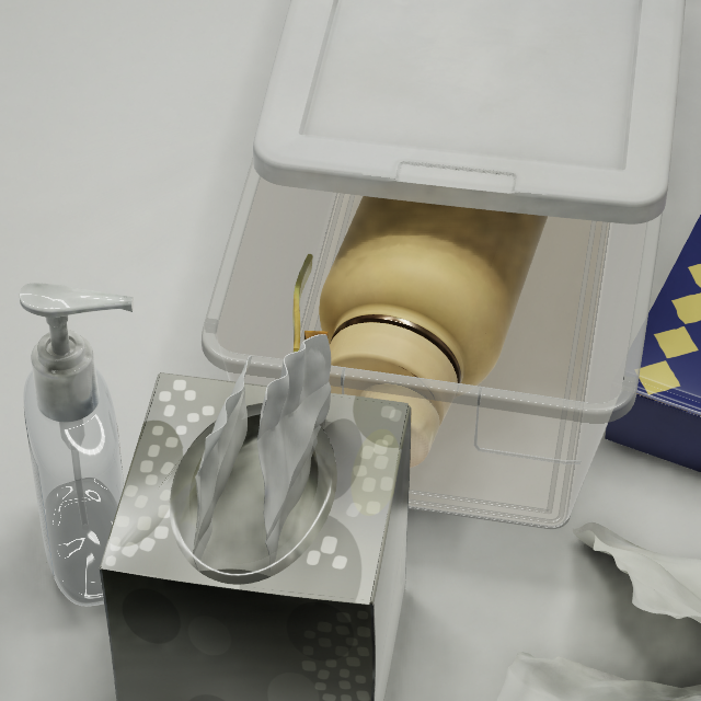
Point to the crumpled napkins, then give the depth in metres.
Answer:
(644, 566), 1.021 metres

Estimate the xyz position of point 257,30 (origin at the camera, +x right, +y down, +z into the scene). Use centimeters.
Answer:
(-5.6, -19.3, 135.2)

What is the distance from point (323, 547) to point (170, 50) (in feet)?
1.646

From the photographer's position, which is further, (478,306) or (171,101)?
(171,101)

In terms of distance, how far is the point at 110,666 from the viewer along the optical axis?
1.034m

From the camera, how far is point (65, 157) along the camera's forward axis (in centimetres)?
127.3

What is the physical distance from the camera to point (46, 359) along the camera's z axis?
0.970 meters

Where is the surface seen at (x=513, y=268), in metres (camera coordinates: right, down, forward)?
(0.081, -0.041, 1.119)

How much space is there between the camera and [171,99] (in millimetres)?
1308

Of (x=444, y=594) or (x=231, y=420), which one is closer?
(x=231, y=420)

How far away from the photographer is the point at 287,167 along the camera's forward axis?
3.539 ft

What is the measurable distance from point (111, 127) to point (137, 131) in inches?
0.62

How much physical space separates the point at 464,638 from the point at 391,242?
19.5cm

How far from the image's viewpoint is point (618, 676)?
103.4cm

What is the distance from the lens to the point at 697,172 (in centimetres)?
127.0

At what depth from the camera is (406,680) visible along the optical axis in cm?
103.1

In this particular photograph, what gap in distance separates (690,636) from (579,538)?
7.2cm

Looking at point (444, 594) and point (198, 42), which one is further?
point (198, 42)

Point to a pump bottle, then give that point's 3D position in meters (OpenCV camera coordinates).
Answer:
(76, 401), at (-0.120, 0.022, 0.983)
